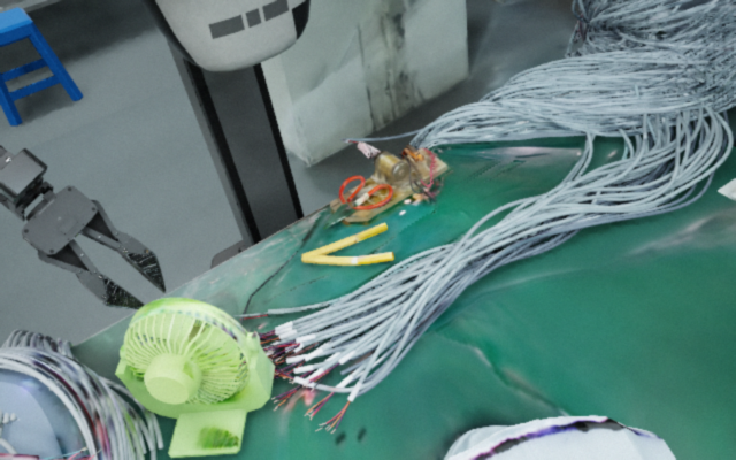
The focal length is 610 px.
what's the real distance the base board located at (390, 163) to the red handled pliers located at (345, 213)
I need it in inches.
4.8 inches or so.
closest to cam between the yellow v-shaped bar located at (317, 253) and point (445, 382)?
Point (445, 382), it seems.
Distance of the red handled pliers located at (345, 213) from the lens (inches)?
About 40.3 inches.
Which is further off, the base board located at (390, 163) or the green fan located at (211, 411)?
The base board is further away.
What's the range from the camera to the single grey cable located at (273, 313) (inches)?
Maybe 34.7 inches.
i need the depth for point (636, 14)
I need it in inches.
That's 42.3 inches.
